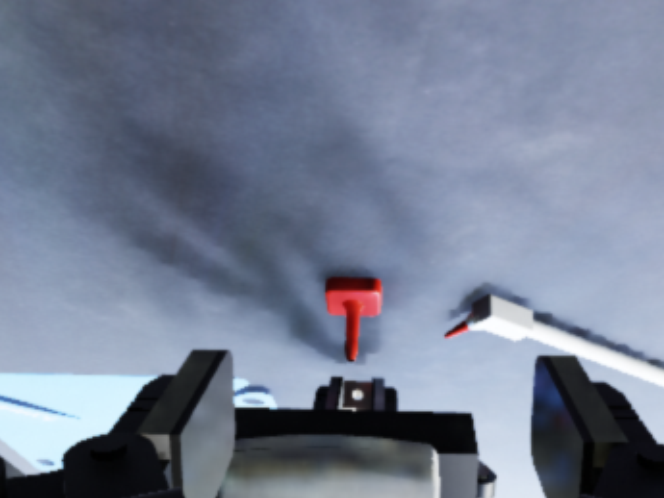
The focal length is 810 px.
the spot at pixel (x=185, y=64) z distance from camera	26 centimetres
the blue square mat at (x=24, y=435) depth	60 centimetres
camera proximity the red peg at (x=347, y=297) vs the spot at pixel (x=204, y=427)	the spot at pixel (x=204, y=427)
